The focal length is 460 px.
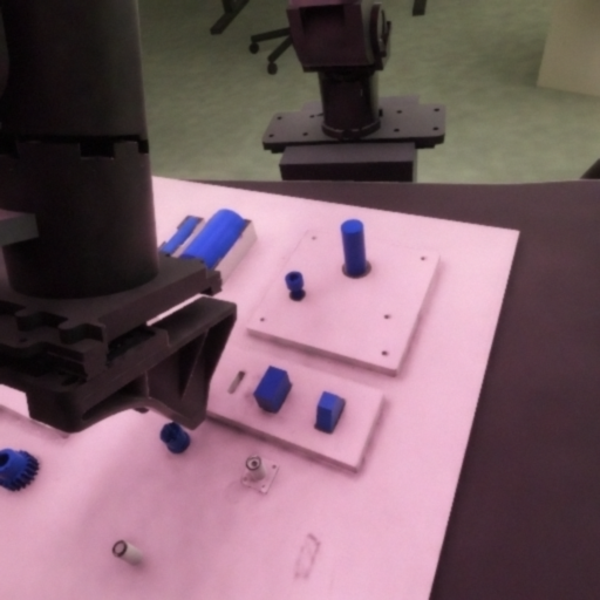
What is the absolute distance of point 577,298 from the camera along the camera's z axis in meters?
0.316

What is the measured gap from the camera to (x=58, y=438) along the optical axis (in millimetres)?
300

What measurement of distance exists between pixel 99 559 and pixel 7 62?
0.237 m

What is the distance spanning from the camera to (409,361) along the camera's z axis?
0.297 m

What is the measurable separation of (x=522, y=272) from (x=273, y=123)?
33.9cm

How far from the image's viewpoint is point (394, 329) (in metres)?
0.304

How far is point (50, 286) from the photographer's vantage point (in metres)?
0.165

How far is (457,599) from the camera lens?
8.45 inches

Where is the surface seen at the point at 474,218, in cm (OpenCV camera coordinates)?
(14.5, -6.8, 38.5)

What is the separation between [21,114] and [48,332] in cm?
6.9

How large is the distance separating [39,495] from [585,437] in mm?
316

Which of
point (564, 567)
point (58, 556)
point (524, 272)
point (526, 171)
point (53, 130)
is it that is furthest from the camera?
point (526, 171)

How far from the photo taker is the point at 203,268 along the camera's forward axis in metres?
0.204

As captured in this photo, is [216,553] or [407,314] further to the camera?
[407,314]

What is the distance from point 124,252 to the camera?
0.563 feet

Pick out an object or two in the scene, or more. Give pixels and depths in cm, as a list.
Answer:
- small blue block [277,388]: 27.0 cm
- small blue gear [12,466]: 27.1 cm
- large blue cylinder [224,226]: 37.3 cm
- thin blue rod [188,232]: 40.7 cm

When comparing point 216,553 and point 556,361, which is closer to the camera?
point 216,553

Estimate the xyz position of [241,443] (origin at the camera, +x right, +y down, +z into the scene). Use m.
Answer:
(-0.035, 0.086, 0.277)
